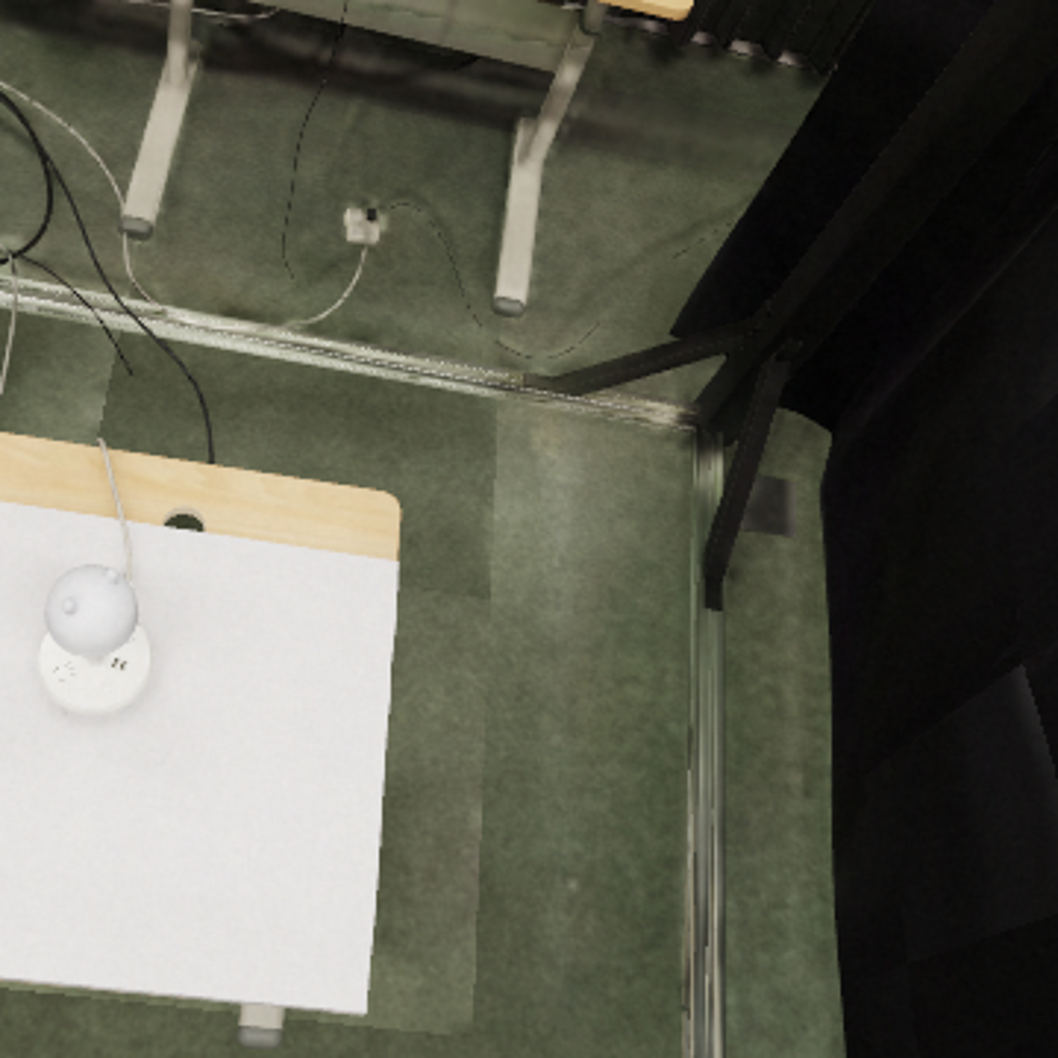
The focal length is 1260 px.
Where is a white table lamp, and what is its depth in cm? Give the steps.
Pixel: (86, 677)
Edges: (41, 640), (149, 640)
Apparent size = 149 - 41 = 108 px
Physical size: about 11.2 cm
Distance from the camera = focal length * physical size / apparent size = 1260 * 11.2 / 108 = 130.7 cm
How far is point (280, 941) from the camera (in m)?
1.256
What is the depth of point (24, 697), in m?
1.318
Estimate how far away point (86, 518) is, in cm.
142.3
